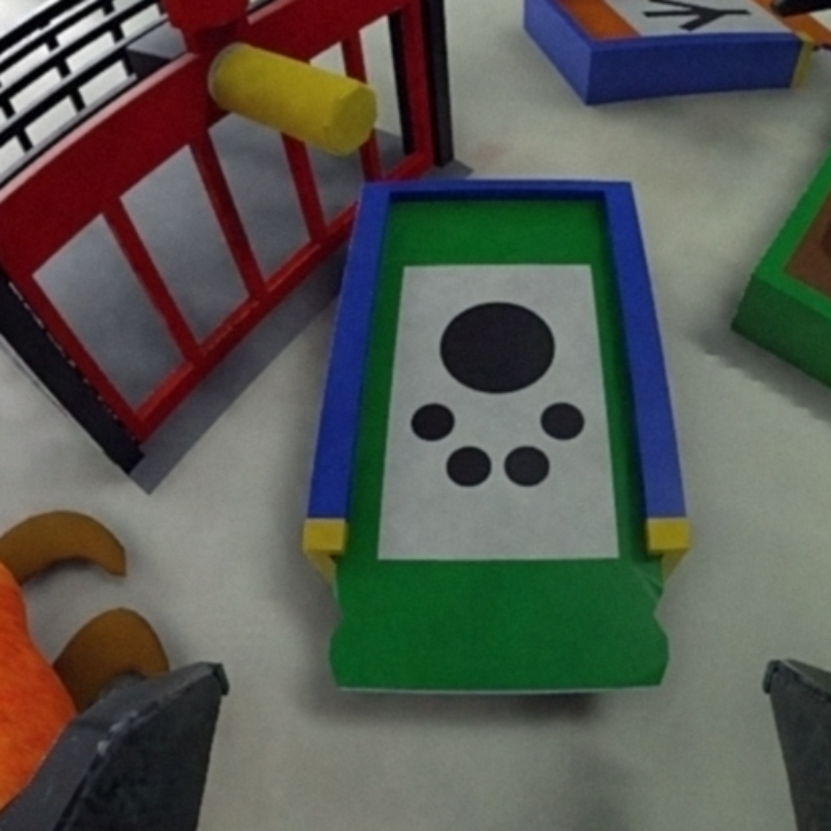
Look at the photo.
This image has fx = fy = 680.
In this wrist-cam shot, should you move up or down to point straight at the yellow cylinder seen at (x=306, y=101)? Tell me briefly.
In the picture, up.
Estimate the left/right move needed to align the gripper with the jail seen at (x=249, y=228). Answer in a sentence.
It's 7.6 cm to the left.
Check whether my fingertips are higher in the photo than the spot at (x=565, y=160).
No.
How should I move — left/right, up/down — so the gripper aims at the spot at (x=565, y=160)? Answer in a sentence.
That's 2.2 cm to the right and 7.9 cm up.
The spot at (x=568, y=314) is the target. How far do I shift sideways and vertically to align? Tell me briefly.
Roughly 1.6 cm to the right and 4.0 cm up.
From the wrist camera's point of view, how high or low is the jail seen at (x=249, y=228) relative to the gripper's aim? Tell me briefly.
Just 6.0 cm up.
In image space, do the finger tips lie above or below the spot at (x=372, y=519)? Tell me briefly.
In the frame, the finger tips are below the spot at (x=372, y=519).
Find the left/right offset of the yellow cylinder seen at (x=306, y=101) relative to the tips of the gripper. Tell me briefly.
Should be 3.4 cm to the left.
